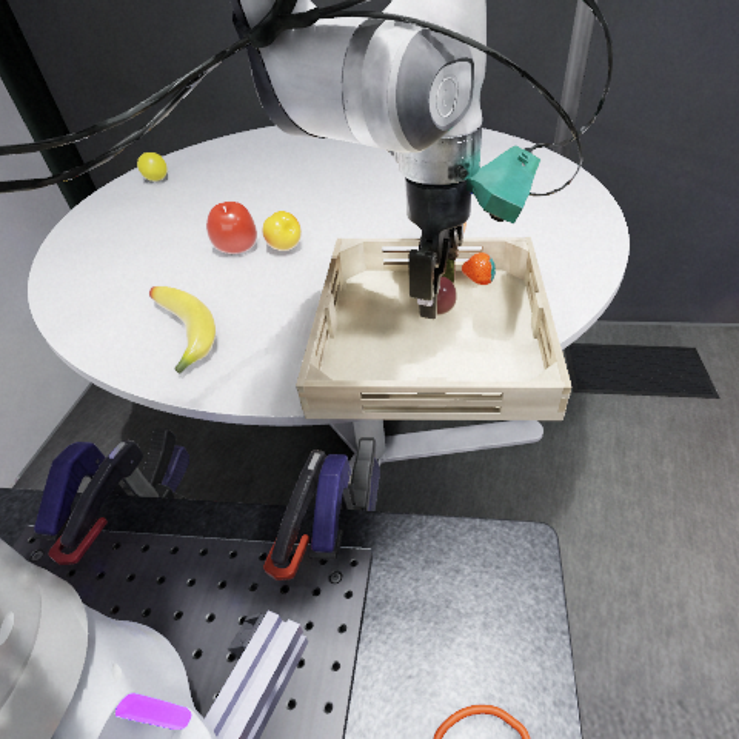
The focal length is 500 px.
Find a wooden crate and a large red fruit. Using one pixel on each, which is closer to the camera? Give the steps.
Wooden crate: at (399, 364), depth ~ 61.0 cm
Large red fruit: at (228, 237), depth ~ 77.4 cm
Compare the depths: 61.0 < 77.4
Closer: wooden crate
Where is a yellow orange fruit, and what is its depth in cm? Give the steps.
Pixel: (287, 234)
Opposite edges: (268, 217), (295, 244)
Size in pixels = sqrt((295 - 268)**2 + (244 - 217)**2) = 38 px
Real size ~ 5.6 cm
Depth = focal length * real size / size in pixels = 500 * 5.6 / 38 = 73.7 cm
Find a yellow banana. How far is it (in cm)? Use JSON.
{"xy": [182, 300], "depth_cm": 65.7}
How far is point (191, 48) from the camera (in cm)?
131.7
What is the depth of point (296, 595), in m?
0.397
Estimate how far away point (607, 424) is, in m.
1.494
